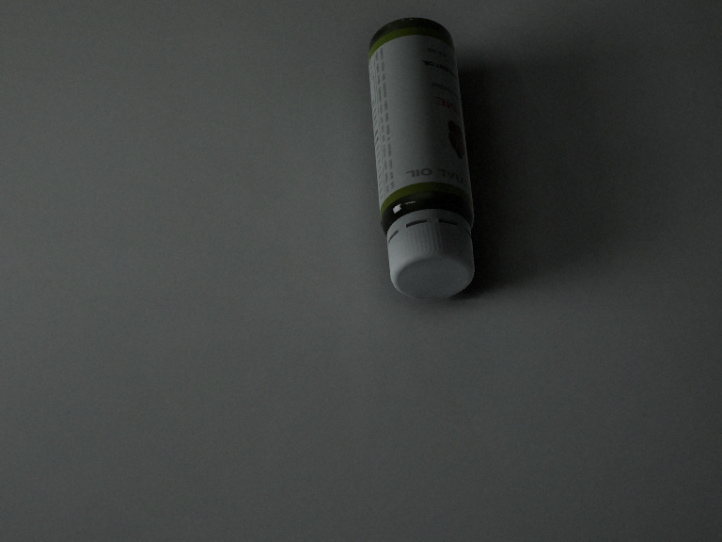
**What's the distance to the bottle @ [415, 61] from the camera position?**
44.1 cm

**Please report the distance between the lens and pixel [99, 540].**
40.7 cm

**What is the depth value of pixel [468, 163]?**
45.1 cm

**depth from camera for pixel [502, 383]**
41.2 cm

**How far does pixel [99, 535] lie from the point of view of this shot?**
40.8 cm

**I want the one farther from the camera, pixel [415, 14] or pixel [695, 534].**
pixel [415, 14]

